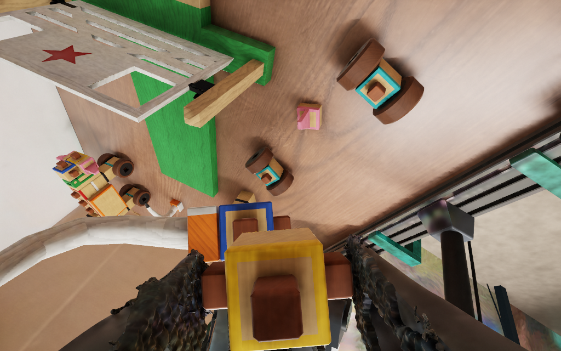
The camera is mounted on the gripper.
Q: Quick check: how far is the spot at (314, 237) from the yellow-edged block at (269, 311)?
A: The real-world distance between the spot at (314, 237) and the yellow-edged block at (269, 311) is approximately 2.9 centimetres.
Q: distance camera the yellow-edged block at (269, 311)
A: Along the camera's viewing axis, the yellow-edged block at (269, 311) is 6.1 centimetres out.
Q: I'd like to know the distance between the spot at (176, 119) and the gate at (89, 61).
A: A string stretched from the spot at (176, 119) to the gate at (89, 61) would measure 19.0 centimetres.
